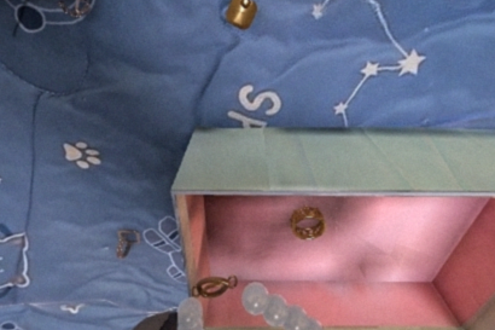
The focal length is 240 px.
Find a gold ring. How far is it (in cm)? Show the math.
Position in the image: (310, 236)
Edges: (291, 228), (323, 217)
Apparent size = √((323 − 291)² + (228 − 217)²) = 34 px
Physical size ≈ 2.3 cm
Depth = focal length × physical size / apparent size = 240 × 2.3 / 34 = 16.2 cm
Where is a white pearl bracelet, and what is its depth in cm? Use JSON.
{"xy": [267, 302], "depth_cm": 8.6}
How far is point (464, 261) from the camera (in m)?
0.184
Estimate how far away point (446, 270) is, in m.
0.200
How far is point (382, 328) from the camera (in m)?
0.185
